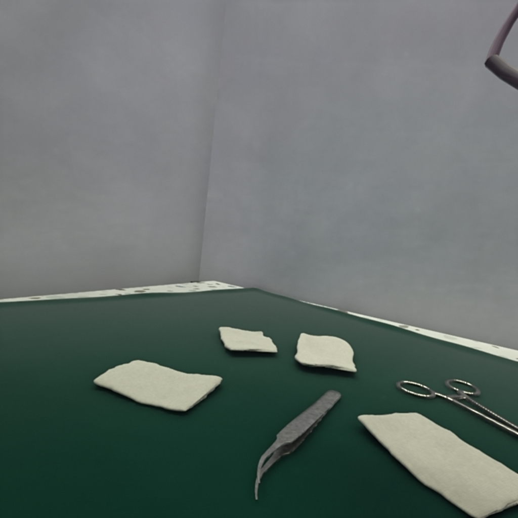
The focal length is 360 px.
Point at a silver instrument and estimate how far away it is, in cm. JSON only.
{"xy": [313, 415], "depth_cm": 21.6}
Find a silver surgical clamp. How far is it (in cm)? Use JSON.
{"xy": [512, 428], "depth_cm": 23.5}
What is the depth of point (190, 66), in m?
0.672
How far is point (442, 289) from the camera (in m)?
0.511
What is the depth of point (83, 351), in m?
0.287
